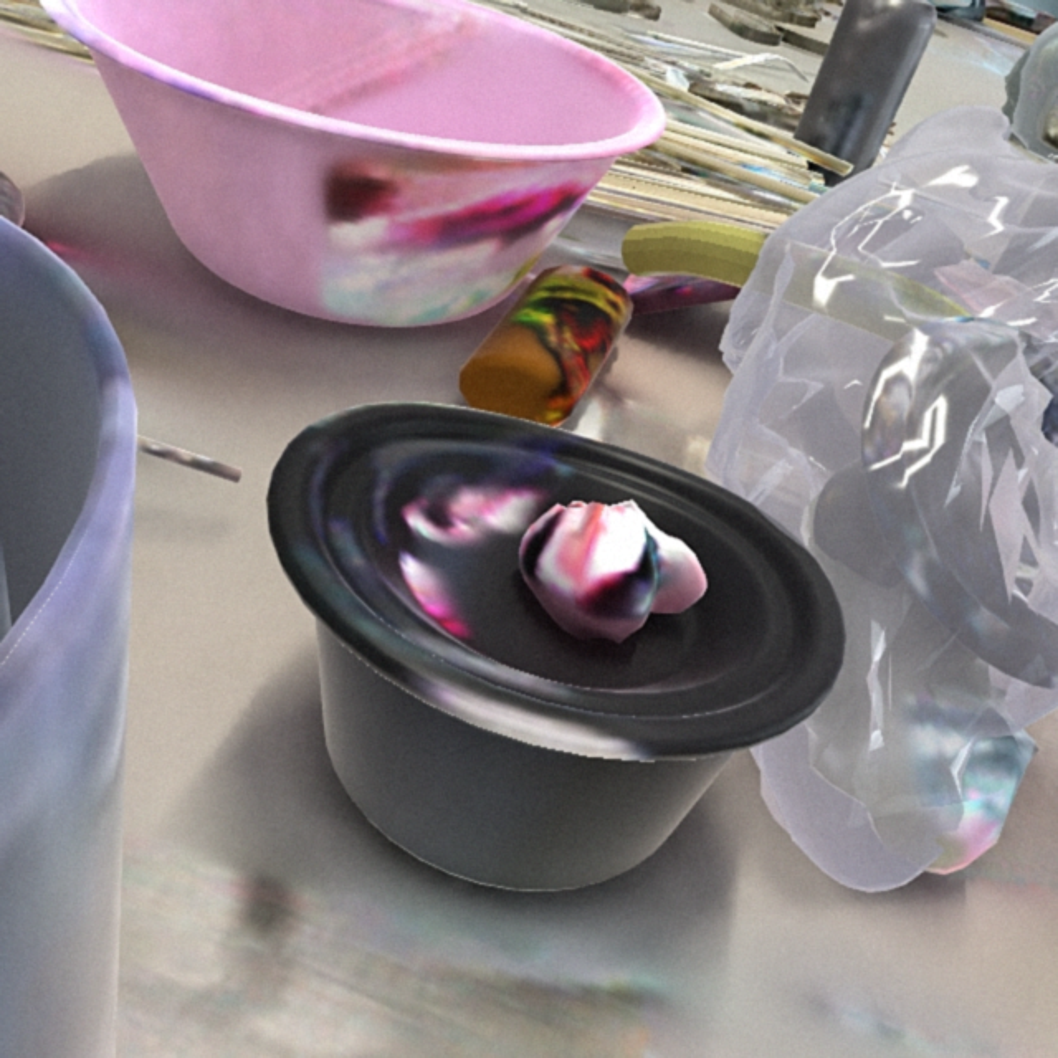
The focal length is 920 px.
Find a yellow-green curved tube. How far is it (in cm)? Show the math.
Pixel: (663, 242)
Edge pixels: (691, 275), (698, 219)
Span in pixels = √((698 − 691)² + (275 − 219)²) = 56 px
Physical span ≈ 1.9 cm
Depth = focal length × physical span / span in pixels = 920 × 1.9 / 56 = 31.2 cm
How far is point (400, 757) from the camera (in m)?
0.17
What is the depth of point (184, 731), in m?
0.21
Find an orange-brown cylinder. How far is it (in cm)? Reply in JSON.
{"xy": [538, 371], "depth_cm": 32.4}
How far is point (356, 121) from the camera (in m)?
0.47
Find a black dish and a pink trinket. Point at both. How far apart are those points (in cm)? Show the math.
Black dish: at (384, 564), depth ≈ 17.7 cm
Pink trinket: at (595, 592), depth ≈ 18.0 cm
Gap across the image ≈ 4.1 cm
Depth gap = 18.0 − 17.7 = 0.3 cm
Straight-line distance = √(gap across the image² + depth gap²) = √(4.1² + 0.3²) = 4.1 cm
